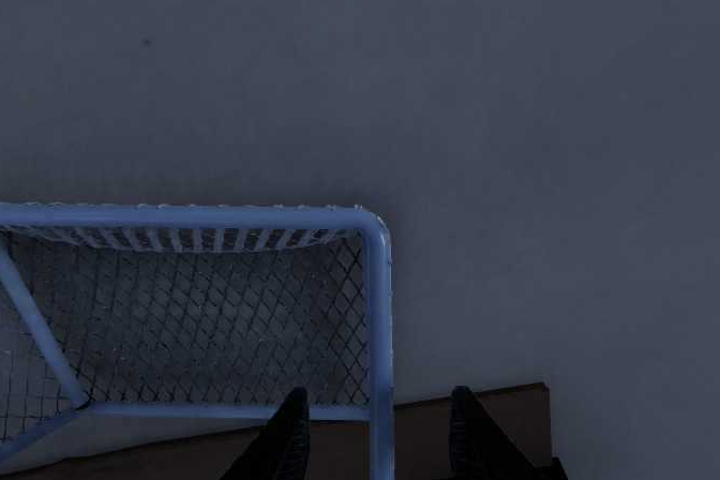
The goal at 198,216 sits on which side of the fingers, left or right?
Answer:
left
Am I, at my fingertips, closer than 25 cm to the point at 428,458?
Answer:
Yes
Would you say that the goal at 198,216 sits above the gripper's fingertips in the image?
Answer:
Yes
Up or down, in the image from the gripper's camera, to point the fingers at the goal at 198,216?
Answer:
up
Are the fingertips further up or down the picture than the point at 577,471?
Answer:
Up
